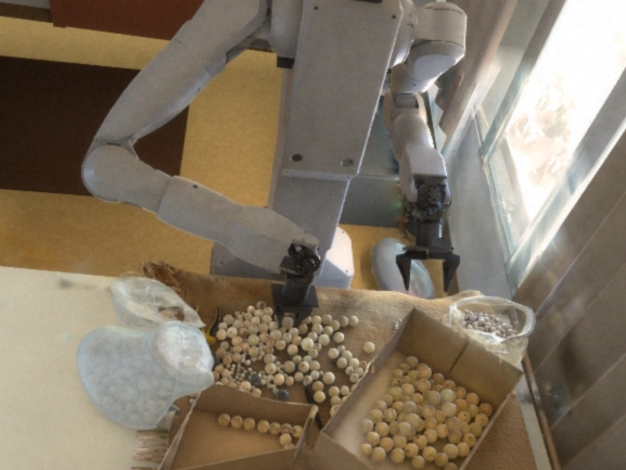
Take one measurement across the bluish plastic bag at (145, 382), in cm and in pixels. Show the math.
Real span ≈ 21.2 cm
Edges: (142, 326), (149, 429)
Span in the image = √((149 − 142)² + (429 − 326)²) = 103 px
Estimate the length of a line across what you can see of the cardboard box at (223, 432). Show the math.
Real span ≈ 28.8 cm
Edges: (171, 444), (316, 412)
Span in the image = √((316 − 171)² + (444 − 412)²) = 148 px
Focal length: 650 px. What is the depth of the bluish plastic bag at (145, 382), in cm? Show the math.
Distance from the camera = focal length × real span ÷ span in the image = 650 × 21.2 ÷ 103 = 133.8 cm
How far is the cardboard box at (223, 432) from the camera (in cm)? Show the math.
Distance from the camera = focal length × real span ÷ span in the image = 650 × 28.8 ÷ 148 = 126.5 cm
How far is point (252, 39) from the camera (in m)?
1.381
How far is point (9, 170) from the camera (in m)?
2.809
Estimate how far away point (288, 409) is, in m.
1.324
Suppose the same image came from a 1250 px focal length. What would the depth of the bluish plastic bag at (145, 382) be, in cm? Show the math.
Distance from the camera = focal length × real span ÷ span in the image = 1250 × 21.2 ÷ 103 = 257.3 cm
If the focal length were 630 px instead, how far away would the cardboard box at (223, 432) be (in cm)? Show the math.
Distance from the camera = focal length × real span ÷ span in the image = 630 × 28.8 ÷ 148 = 122.6 cm
